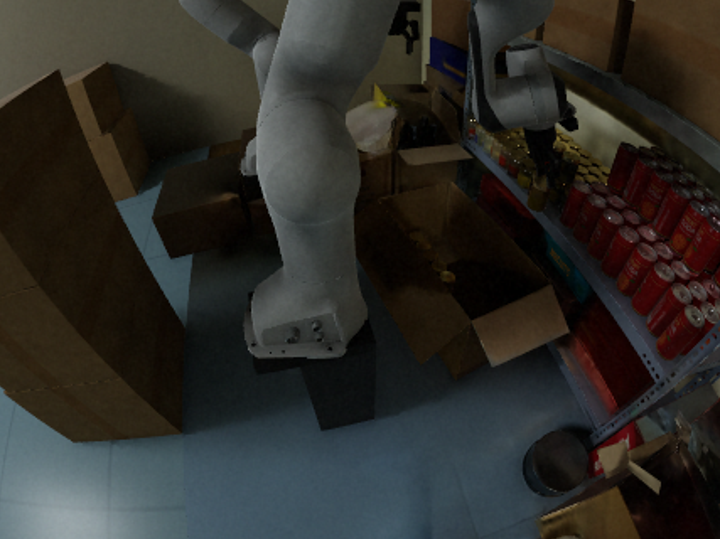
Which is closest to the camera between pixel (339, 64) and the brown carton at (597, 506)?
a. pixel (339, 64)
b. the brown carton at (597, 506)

a. pixel (339, 64)

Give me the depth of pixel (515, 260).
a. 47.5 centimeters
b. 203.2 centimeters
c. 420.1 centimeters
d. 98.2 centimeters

d. 98.2 centimeters

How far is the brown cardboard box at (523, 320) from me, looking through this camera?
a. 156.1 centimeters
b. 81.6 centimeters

b. 81.6 centimeters

